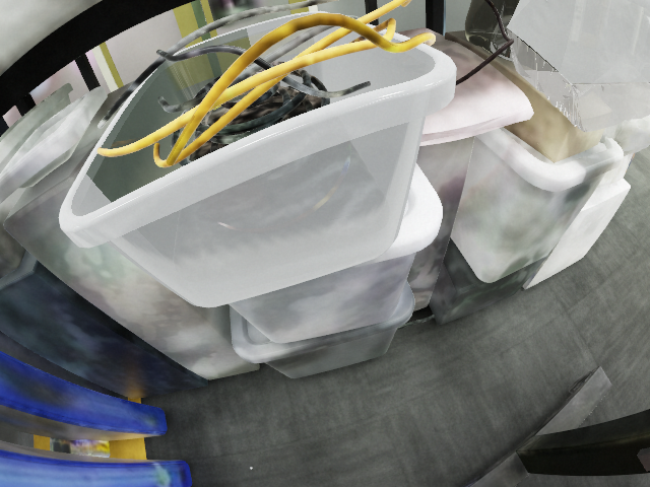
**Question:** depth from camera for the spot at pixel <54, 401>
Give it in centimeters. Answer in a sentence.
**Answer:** From where the picture was taken, the spot at pixel <54, 401> is about 28.0 cm away.

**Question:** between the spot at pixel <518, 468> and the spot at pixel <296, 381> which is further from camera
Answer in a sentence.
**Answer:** Out of the spot at pixel <518, 468> and the spot at pixel <296, 381>, the one further from the camera is the spot at pixel <296, 381>.

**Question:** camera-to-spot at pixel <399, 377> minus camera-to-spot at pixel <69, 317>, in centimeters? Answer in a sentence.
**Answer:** Seen from the camera, the spot at pixel <399, 377> lies further off than the spot at pixel <69, 317> by about 30.6 cm.

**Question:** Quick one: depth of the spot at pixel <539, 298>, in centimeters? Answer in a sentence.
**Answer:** The spot at pixel <539, 298> lies at roughly 69.2 cm from the camera.

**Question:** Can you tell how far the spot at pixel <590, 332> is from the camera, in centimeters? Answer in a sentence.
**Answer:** In this image, the depth of the spot at pixel <590, 332> is roughly 58.9 cm.

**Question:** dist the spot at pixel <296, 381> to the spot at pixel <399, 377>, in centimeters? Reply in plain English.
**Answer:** Straight-line distance, the spot at pixel <296, 381> to the spot at pixel <399, 377>: 25.0 cm.

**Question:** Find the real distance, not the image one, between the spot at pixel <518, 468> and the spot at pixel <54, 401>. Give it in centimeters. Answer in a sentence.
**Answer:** Measured in 3D, the distance from the spot at pixel <518, 468> to the spot at pixel <54, 401> is 85.4 cm.

